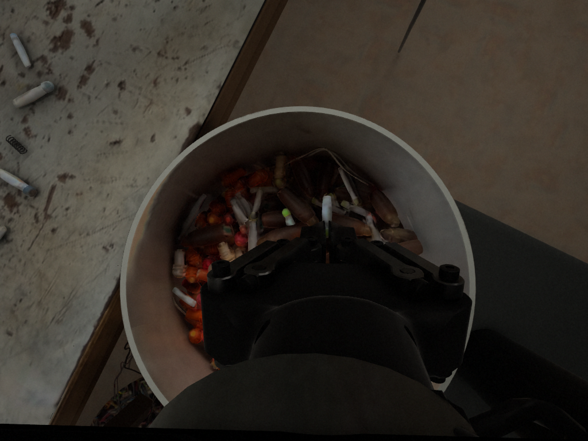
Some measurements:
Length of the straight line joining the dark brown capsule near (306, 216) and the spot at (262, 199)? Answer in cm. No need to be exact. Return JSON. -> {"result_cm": 4}
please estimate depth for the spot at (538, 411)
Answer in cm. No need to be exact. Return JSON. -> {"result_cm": 8}
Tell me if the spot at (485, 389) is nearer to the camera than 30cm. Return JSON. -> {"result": false}
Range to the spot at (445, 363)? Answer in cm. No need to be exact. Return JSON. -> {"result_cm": 12}
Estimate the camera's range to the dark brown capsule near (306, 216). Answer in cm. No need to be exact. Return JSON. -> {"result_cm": 25}
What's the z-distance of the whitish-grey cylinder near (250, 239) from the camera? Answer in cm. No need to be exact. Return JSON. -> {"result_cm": 26}
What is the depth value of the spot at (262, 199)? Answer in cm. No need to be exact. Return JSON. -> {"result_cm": 28}
